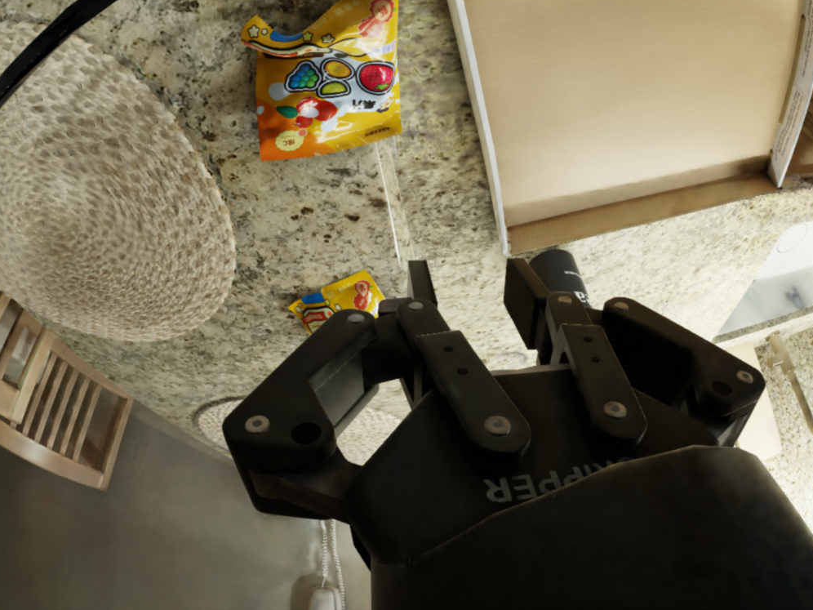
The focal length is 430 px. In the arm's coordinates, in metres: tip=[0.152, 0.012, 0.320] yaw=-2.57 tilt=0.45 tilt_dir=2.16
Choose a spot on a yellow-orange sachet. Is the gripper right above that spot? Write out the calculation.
Yellow-orange sachet: at (321, 64)
Spot straight below the gripper: (418, 58)
Offset right in the picture ≈ -0.067 m
Offset up in the picture ≈ 0.046 m
Picture right, in the arm's axes = (cos(yaw), sin(yaw)) = (cos(-2.57), sin(-2.57)) = (-0.841, -0.541)
Picture up, in the arm's axes = (-sin(yaw), cos(yaw)) = (0.541, -0.841)
Move = offset right × picture right + offset up × picture up = -0.067 × (-0.841, -0.541) + 0.046 × (0.541, -0.841) = (0.081, -0.002) m
Goal = tip + move = (0.152, 0.012) + (0.081, -0.002) = (0.233, 0.010) m
Length of the move = √(0.081² + (-0.002)²) = 0.081 m
Lined up (within 0.02 m)? 0.081 ≥ 0.02, so no
